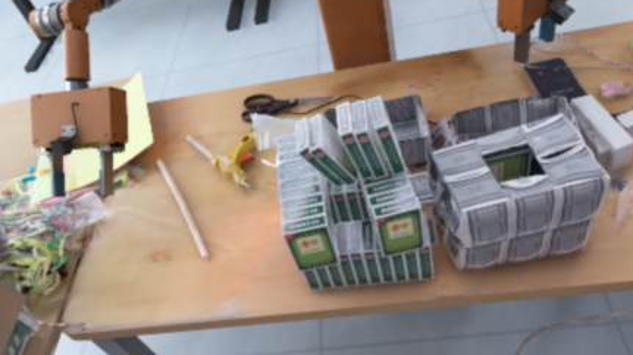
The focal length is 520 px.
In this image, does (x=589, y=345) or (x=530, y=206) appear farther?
(x=589, y=345)

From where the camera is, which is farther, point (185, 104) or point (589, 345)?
point (589, 345)

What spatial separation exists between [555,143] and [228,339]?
124.6 cm

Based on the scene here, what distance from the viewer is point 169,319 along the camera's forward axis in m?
0.84

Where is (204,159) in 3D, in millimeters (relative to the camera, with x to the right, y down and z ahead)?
(-235, -38, 1087)

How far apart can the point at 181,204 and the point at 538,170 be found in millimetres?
631

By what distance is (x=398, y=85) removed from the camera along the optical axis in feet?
3.64

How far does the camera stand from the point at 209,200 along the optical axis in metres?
1.00

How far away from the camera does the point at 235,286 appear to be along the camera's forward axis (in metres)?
0.85

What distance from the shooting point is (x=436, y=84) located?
1087mm

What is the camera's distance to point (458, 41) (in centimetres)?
241.6

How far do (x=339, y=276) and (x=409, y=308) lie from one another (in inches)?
4.50

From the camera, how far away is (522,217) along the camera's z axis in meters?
0.66

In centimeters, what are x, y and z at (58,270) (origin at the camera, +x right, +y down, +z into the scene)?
(-47.4, 17.1, 93.6)

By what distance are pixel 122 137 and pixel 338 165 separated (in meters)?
0.38

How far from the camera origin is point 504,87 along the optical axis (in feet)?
3.40

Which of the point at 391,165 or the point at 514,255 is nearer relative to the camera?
the point at 391,165
